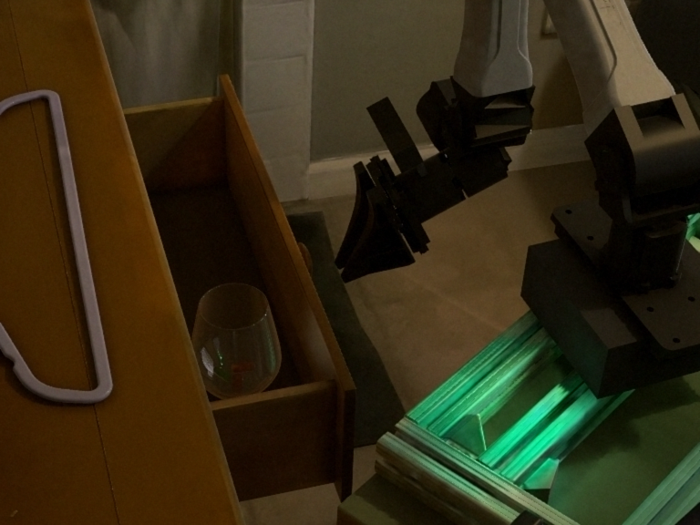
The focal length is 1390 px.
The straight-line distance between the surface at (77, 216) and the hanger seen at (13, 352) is 17.5 cm.
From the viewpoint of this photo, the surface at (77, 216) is 121.2 cm away.
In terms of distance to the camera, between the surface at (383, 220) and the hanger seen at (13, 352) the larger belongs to the surface at (383, 220).
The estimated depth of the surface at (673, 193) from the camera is 116.0 cm.
